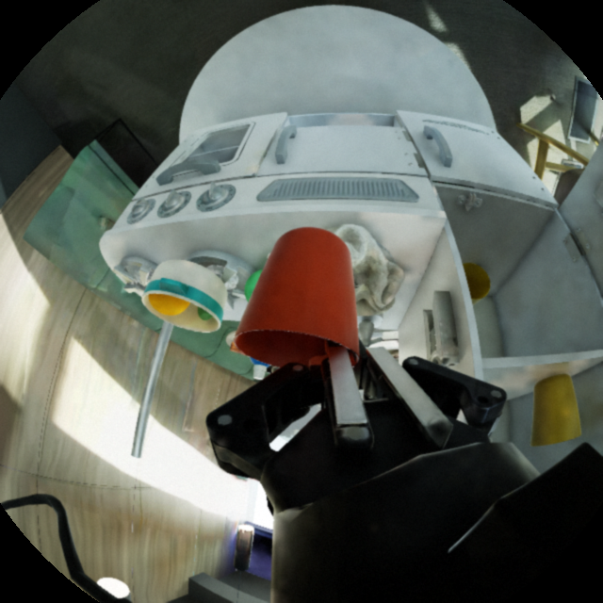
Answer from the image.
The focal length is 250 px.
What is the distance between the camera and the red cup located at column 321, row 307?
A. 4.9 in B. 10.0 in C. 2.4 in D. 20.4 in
A.

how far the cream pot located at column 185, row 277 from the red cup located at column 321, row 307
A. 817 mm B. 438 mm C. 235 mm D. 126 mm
C.

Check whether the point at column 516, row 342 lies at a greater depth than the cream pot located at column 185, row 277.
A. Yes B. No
A.

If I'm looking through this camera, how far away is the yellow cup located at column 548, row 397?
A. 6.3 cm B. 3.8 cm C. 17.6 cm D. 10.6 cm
C.

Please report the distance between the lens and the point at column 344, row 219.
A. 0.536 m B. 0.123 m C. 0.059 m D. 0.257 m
D.

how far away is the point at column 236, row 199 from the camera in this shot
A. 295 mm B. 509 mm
A.

